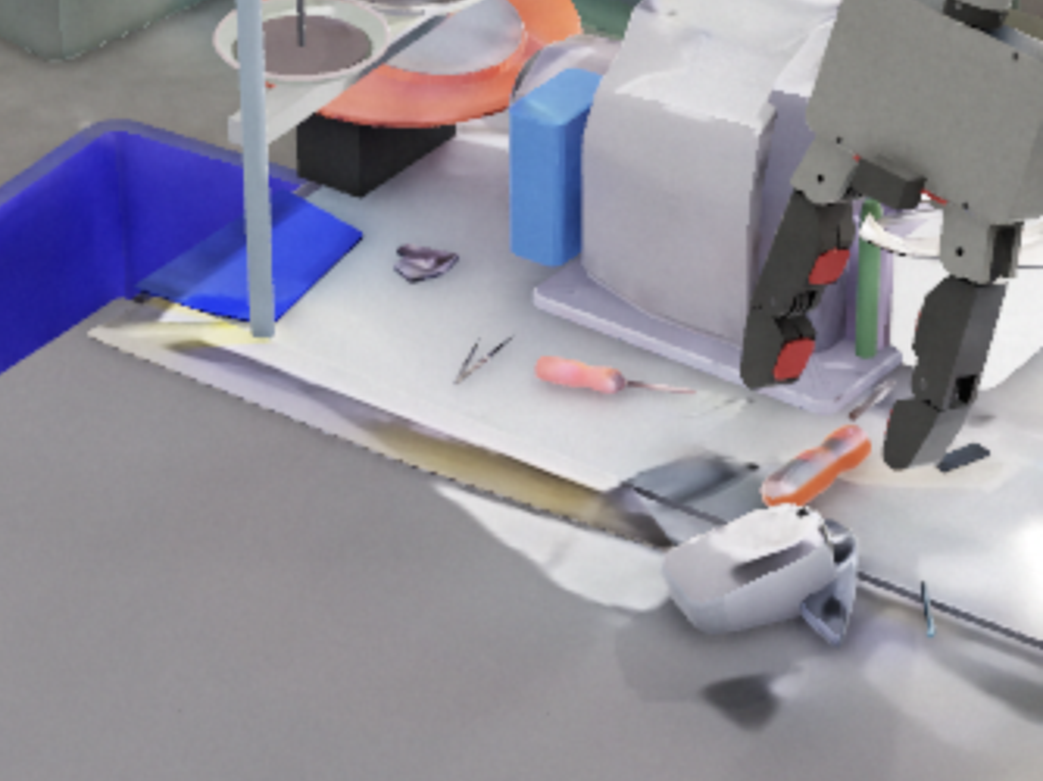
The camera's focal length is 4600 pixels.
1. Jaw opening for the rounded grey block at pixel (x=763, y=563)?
Roughly 7 centimeters.
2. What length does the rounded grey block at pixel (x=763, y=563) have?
Roughly 11 centimeters.
